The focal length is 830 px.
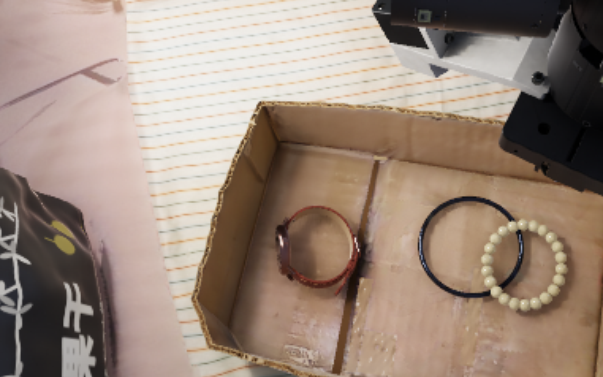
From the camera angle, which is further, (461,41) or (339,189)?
(339,189)

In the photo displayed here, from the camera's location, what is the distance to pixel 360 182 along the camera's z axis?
0.578m

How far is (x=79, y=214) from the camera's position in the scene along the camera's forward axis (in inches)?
23.59

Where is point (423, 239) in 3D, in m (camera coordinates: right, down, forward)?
(0.082, 0.035, 0.557)

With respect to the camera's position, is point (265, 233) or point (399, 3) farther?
point (265, 233)

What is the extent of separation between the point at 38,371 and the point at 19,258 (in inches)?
2.67

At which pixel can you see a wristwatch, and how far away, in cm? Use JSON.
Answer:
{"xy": [282, 257], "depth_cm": 53.6}

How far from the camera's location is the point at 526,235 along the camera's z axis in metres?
0.548

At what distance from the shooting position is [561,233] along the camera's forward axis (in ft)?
1.789

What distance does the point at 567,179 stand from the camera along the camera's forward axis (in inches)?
14.33

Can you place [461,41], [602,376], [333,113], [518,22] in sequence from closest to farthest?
1. [518,22]
2. [461,41]
3. [602,376]
4. [333,113]

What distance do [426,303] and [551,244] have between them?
0.092m

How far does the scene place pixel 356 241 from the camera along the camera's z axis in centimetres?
54.8

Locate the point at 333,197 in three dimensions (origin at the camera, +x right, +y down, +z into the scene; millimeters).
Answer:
(22, 6, 577)

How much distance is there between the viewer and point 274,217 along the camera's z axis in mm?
578

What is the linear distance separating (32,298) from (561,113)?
0.324 metres

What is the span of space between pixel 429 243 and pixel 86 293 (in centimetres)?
22.6

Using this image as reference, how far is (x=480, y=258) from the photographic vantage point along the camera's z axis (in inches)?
21.55

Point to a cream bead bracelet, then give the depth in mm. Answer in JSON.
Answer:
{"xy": [499, 295], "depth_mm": 526}
